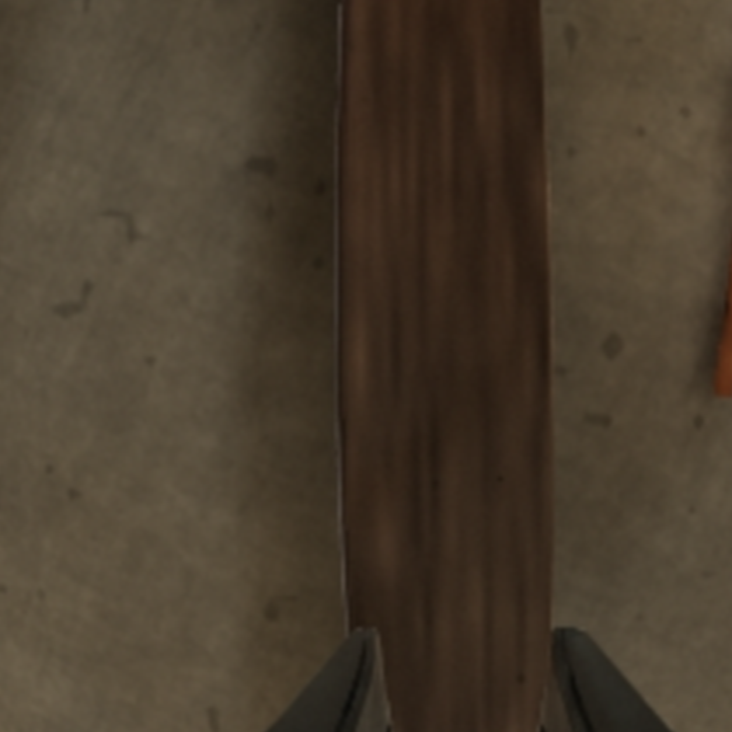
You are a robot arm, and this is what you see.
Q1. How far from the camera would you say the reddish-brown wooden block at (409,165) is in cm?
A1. 14.3 centimetres.

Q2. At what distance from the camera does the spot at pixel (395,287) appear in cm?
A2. 14.3 centimetres.

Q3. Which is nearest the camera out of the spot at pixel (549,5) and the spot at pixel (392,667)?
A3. The spot at pixel (392,667).

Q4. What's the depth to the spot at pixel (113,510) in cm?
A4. 20.3 centimetres.

